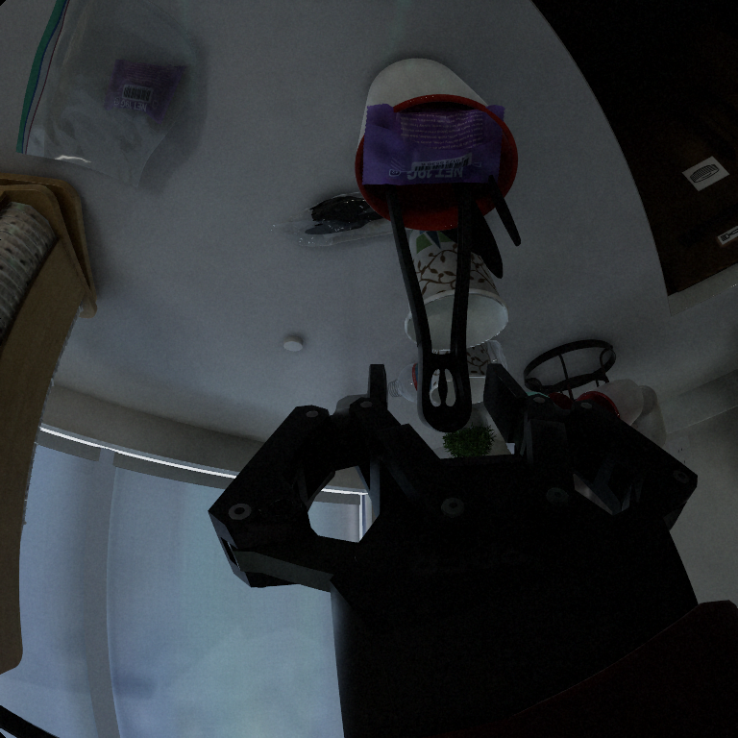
Let me know the depth of the wrapped black cutlery at [320, 225]. (Unit: inches)
Approximately 12.0 in.
Is it more than 7.8 in from the camera to the purple packet at [447, 153]? (yes/no)
No.
Camera distance of the clear zip bag at [127, 62]? (Unit: inches)
Approximately 5.4 in.
